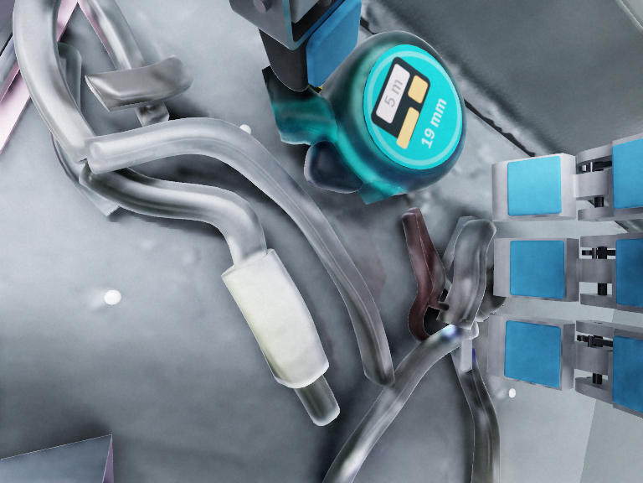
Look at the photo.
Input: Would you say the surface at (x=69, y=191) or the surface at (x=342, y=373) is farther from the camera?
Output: the surface at (x=342, y=373)
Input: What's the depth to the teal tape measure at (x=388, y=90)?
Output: 13.4 cm
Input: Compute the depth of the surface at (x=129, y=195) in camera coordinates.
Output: 12.0 cm
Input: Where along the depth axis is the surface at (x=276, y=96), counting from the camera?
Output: 13.3 cm
